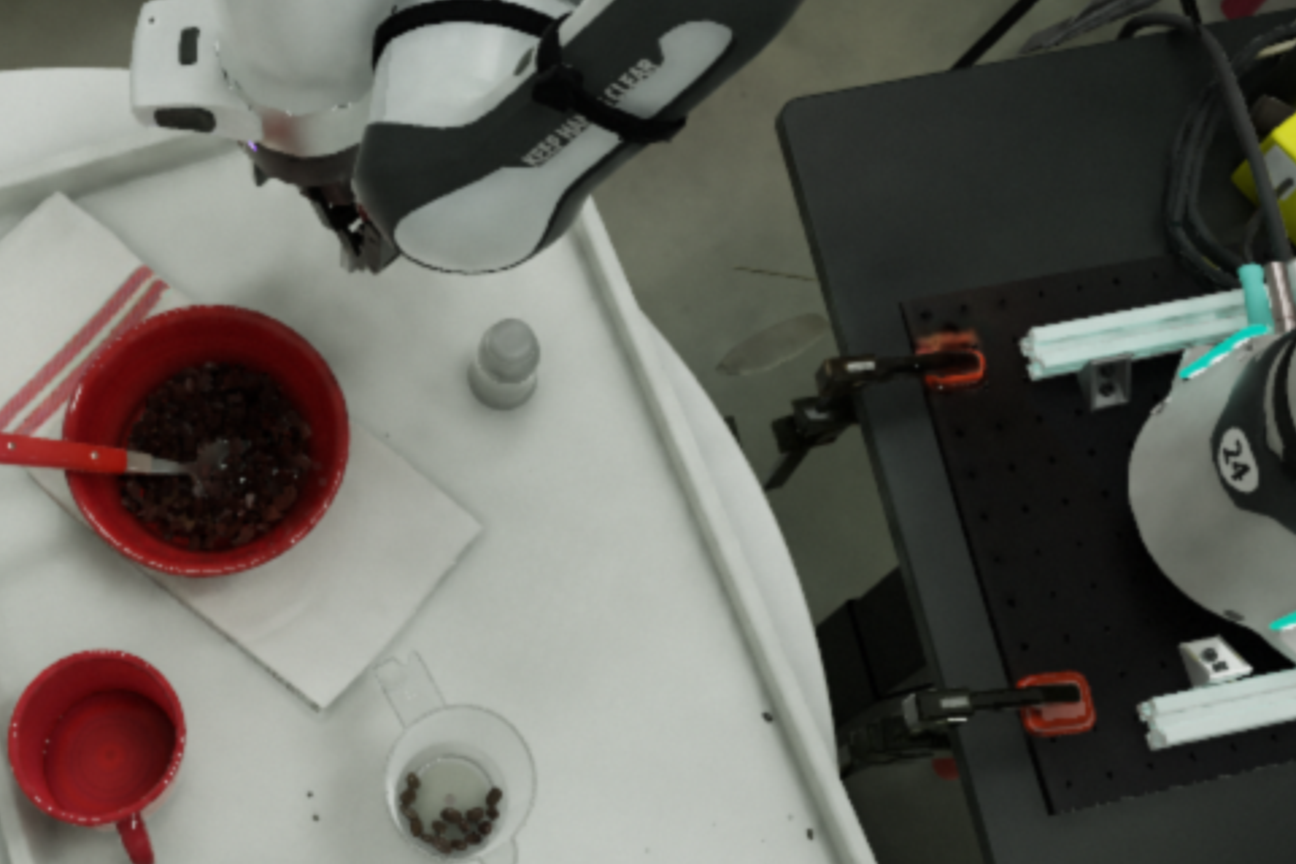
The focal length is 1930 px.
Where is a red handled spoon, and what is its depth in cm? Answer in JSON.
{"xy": [76, 457], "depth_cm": 108.6}
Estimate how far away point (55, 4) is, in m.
2.103
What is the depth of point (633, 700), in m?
1.132
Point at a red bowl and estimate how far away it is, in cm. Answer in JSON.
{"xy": [112, 403], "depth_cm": 114.0}
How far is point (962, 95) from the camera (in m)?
1.243
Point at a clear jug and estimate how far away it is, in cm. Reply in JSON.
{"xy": [460, 762], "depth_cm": 110.6}
